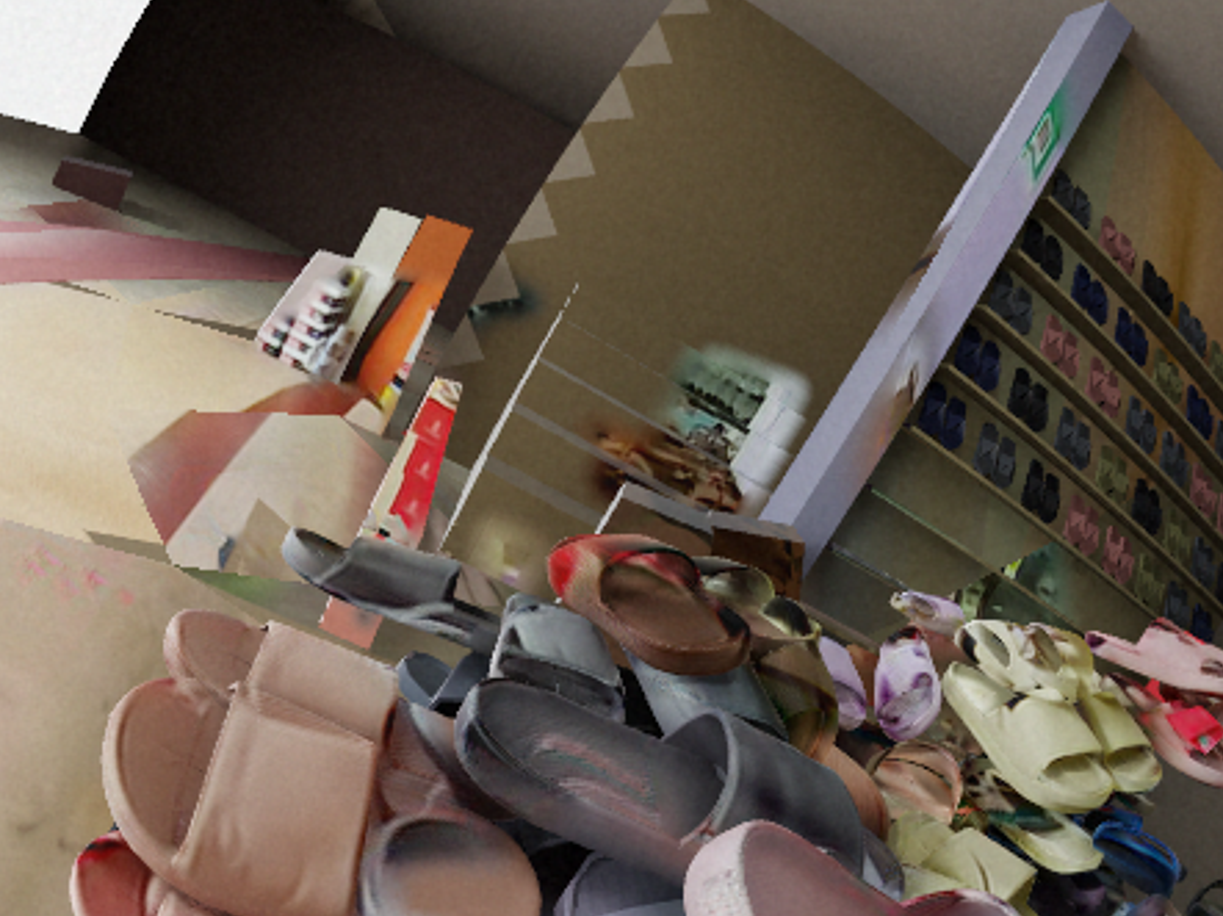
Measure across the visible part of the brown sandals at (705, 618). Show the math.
Actual size ≈ 22.3 cm
Endpoints: (548, 574), (797, 644)
Size in pixels = √((797 − 548)² + (644 − 574)²) = 259 px
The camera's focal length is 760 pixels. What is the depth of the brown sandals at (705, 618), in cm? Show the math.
Depth = focal length × actual size ÷ size in pixels = 760 × 22.3 ÷ 259 = 65.4 cm
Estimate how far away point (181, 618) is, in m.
0.327
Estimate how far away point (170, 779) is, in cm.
25.7
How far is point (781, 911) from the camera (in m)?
0.248
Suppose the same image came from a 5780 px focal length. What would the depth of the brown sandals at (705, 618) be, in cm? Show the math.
Depth = focal length × actual size ÷ size in pixels = 5780 × 22.3 ÷ 259 = 497.7 cm
